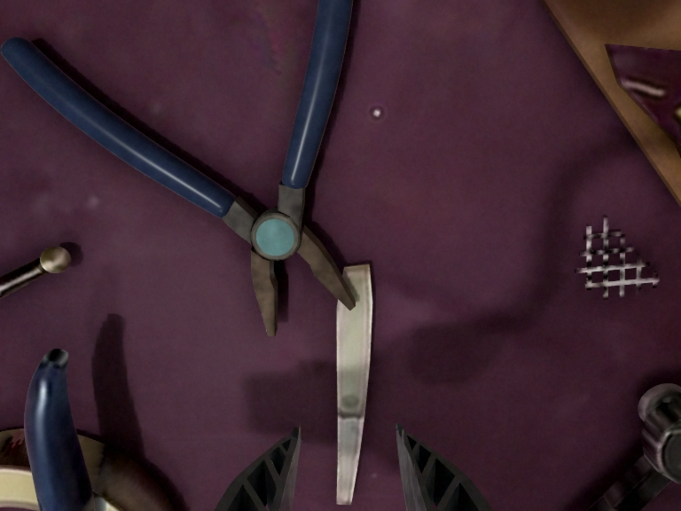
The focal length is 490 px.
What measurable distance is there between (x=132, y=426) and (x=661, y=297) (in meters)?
0.21

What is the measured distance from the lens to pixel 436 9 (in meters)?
0.16

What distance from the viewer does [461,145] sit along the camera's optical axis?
0.17 m

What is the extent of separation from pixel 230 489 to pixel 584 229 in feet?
0.48

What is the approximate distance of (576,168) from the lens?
17.2 cm

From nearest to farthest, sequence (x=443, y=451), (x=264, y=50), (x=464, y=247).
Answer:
(x=264, y=50), (x=464, y=247), (x=443, y=451)

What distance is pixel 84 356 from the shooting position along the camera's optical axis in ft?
0.64

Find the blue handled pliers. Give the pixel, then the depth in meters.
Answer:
(188, 183), 0.160 meters

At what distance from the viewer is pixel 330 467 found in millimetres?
211

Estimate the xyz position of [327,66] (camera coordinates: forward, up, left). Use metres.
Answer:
(0.149, 0.057, 0.004)

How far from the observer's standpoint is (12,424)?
204mm

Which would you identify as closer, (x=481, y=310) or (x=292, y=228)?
(x=292, y=228)

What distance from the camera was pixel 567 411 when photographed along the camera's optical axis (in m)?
0.20

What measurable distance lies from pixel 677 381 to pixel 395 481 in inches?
4.77

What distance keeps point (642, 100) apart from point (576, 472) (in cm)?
15.2

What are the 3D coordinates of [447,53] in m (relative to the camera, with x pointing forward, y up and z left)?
(0.161, 0.066, -0.035)

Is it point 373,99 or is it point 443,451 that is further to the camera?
point 443,451

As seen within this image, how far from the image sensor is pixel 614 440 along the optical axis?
0.21 m

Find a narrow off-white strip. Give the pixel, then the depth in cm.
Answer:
(353, 387), 19.2 cm

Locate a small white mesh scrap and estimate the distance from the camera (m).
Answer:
(588, 255), 0.177 m
